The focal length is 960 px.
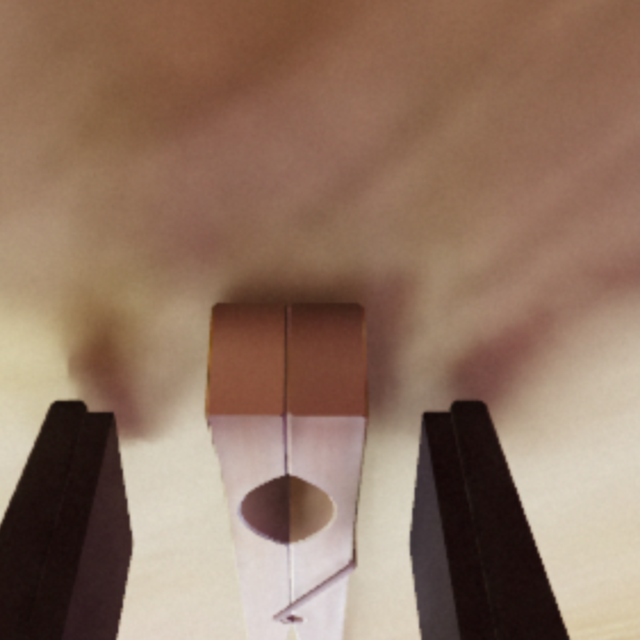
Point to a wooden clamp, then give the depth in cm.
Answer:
(267,386), 9.4 cm

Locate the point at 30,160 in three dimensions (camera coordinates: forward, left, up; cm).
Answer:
(8.3, 2.5, 1.4)

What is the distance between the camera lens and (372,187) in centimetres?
8.6

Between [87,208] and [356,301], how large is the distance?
29 mm

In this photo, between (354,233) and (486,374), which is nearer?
(354,233)

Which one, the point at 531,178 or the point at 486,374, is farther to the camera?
the point at 486,374

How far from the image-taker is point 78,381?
0.370ft

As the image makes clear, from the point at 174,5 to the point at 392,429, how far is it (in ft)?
0.220

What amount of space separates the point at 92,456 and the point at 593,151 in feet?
0.189

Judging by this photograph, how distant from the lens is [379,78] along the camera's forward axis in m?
0.076

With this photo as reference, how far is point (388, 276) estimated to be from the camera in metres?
0.097

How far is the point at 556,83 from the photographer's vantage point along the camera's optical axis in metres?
0.077

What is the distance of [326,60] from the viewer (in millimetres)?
75

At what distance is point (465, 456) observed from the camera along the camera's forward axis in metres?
0.100

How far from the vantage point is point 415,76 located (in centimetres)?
7.6

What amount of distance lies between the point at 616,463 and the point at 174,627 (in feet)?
0.329

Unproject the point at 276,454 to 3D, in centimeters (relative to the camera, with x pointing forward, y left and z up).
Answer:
(9.9, 0.4, -1.4)
